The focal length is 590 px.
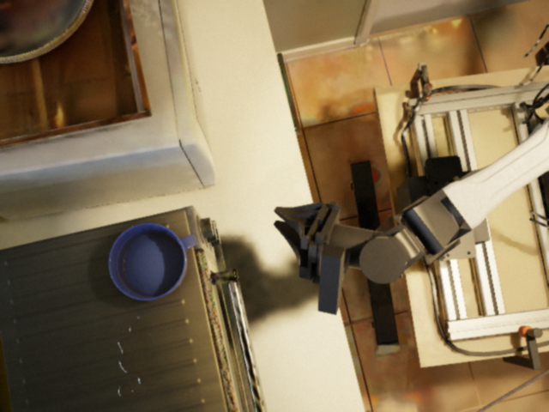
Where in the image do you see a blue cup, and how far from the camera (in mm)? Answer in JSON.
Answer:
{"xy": [140, 257], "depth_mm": 839}

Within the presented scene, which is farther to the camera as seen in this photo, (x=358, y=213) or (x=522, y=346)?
(x=358, y=213)

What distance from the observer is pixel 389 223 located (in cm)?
146.9

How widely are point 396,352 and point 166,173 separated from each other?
51.04 inches

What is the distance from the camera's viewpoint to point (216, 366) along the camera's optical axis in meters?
0.83

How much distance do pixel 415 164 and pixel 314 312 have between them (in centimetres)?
43.2

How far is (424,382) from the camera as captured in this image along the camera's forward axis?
77.64 inches

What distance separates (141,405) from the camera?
0.83 metres

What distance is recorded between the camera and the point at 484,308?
47.99 inches

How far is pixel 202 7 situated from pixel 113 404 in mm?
793

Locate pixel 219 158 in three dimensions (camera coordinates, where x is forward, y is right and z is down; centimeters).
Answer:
(115.3, -10.9, -9.4)

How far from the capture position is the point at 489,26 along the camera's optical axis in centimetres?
220.2

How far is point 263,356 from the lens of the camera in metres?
1.08

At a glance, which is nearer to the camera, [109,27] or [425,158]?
[109,27]

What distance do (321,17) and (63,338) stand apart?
144.4 centimetres

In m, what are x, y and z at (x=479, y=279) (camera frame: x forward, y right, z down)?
(1.222, 0.428, 0.153)

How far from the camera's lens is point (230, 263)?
1116 mm

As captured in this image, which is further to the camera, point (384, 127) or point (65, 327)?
point (384, 127)
